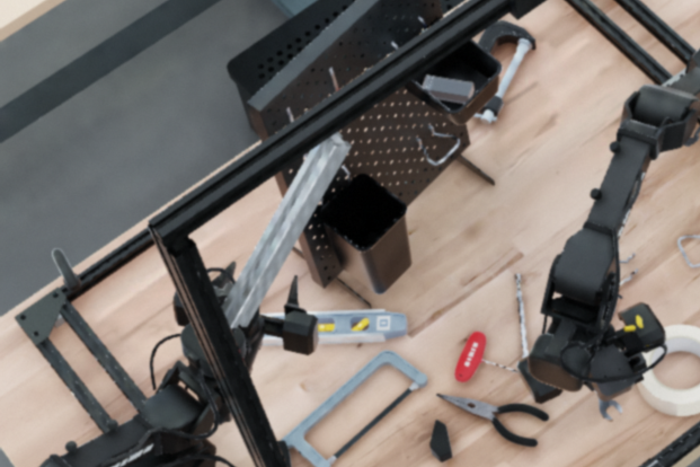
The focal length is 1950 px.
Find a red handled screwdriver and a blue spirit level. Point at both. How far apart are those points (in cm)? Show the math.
Red handled screwdriver: at (462, 371), depth ≈ 260.2 cm
Blue spirit level: at (387, 329), depth ≈ 264.4 cm
Gap in the image plane ≈ 11.6 cm
Depth gap = 264.4 - 260.2 = 4.2 cm
Straight-line distance = √(gap in the image plane² + depth gap²) = √(11.6² + 4.2²) = 12.3 cm
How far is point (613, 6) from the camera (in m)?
2.89
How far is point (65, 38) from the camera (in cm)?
393.2
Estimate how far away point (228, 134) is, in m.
3.77
